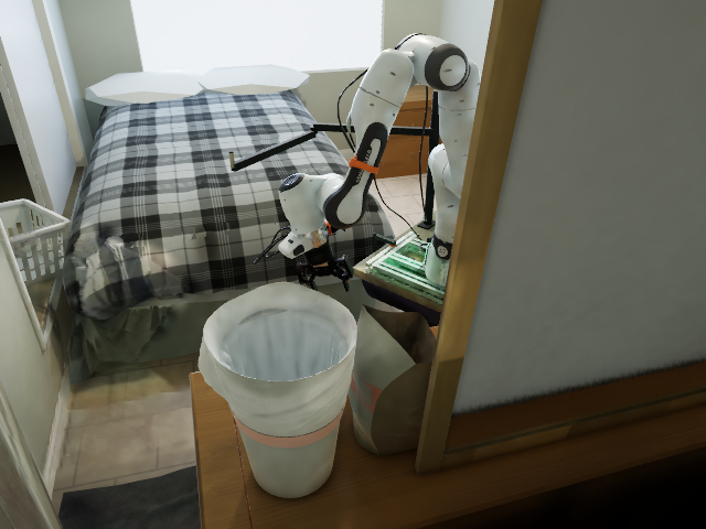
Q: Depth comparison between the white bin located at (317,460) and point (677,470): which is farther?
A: Point (677,470).
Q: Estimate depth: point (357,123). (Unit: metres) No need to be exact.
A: 1.3m.
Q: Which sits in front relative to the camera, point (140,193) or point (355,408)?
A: Point (355,408).
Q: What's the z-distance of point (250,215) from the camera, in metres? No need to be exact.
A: 2.3m.
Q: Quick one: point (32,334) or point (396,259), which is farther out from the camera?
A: Point (32,334).
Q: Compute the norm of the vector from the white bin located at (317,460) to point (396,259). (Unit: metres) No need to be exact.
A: 1.0m.
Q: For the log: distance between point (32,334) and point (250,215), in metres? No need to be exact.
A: 0.9m.
